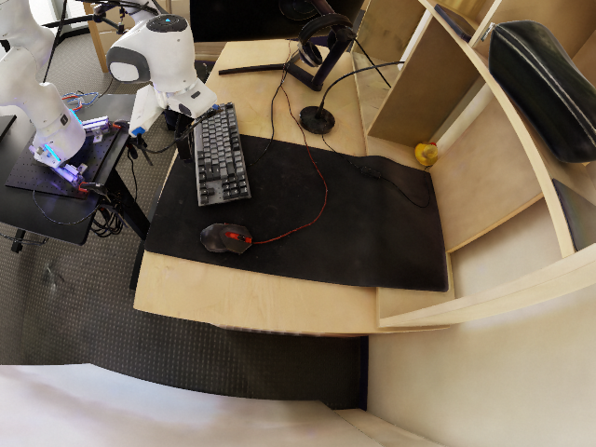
<question>Let me know the depth of the point at (398, 347). Roughly is fine.</question>
<answer>0.95 m.</answer>
<question>depth check: the black desk mat seen at (403, 242) beyond the yellow rubber duck seen at (430, 158)? Return a boolean.</question>
<answer>False</answer>
<question>How much distance lies between the black zippered case seen at (565, 113) and the black gooseneck microphone seen at (309, 124), point to point? Roughly is fine.</question>
<answer>0.70 m.</answer>
